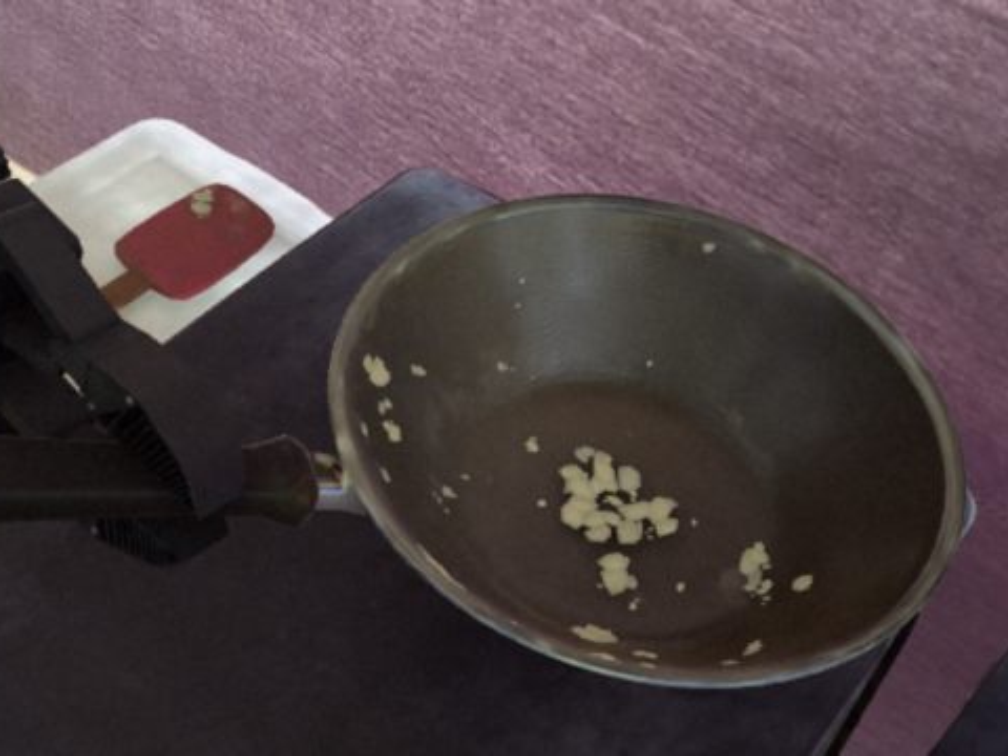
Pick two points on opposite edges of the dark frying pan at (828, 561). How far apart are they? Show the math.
Actual size ~ 24.9 cm
Opposite edges: (344, 316), (948, 564)
Apparent size = sqrt((948 - 344)**2 + (564 - 316)**2) = 653 px
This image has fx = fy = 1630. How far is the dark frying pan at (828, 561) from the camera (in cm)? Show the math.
Distance from the camera = focal length * actual size / apparent size = 1630 * 24.9 / 653 = 62.2 cm
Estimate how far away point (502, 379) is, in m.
0.708
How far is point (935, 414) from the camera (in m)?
0.652
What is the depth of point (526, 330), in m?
0.713
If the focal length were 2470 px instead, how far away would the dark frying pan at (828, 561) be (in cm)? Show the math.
Distance from the camera = focal length * actual size / apparent size = 2470 * 24.9 / 653 = 94.2 cm
